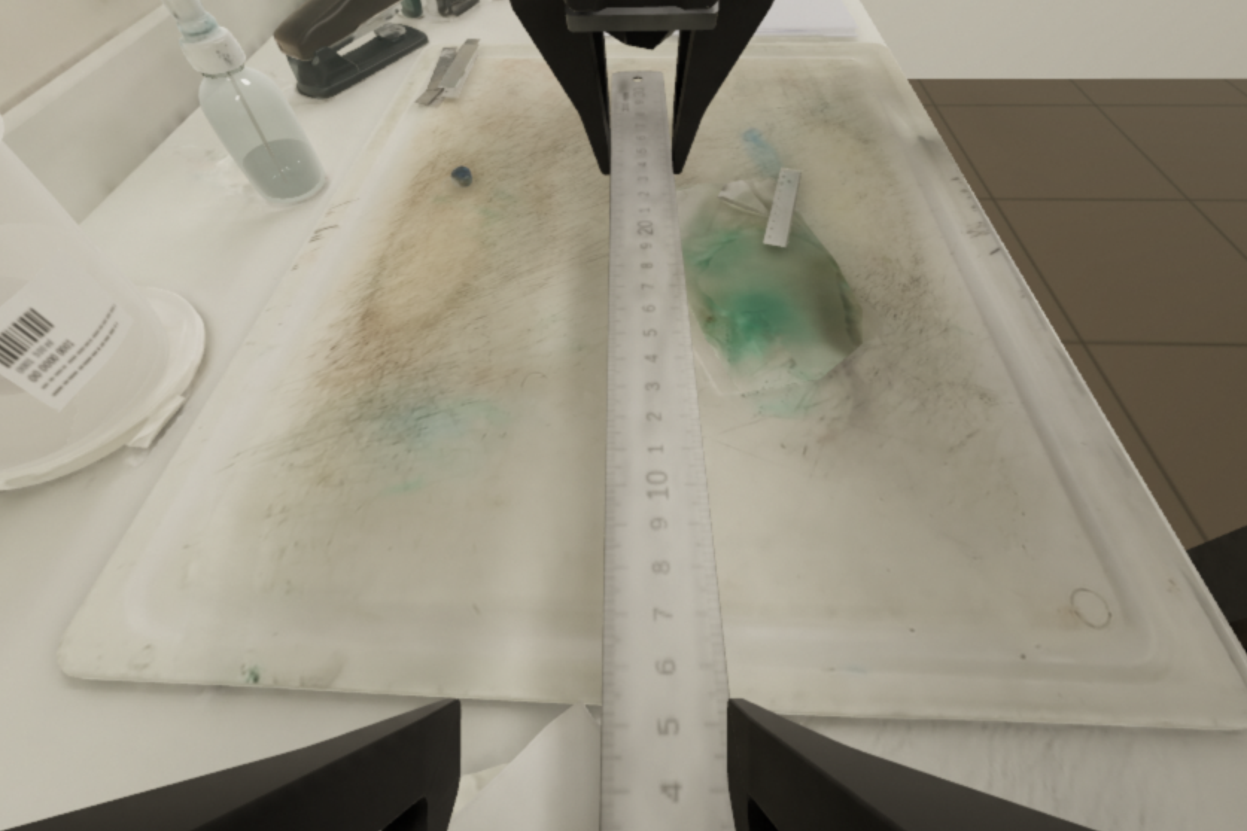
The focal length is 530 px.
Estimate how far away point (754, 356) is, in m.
0.255
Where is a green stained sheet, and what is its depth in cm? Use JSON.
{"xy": [756, 303], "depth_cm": 27.7}
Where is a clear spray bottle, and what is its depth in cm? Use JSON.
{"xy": [251, 128], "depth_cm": 30.8}
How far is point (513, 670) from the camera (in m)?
0.179
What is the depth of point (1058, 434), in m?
0.231
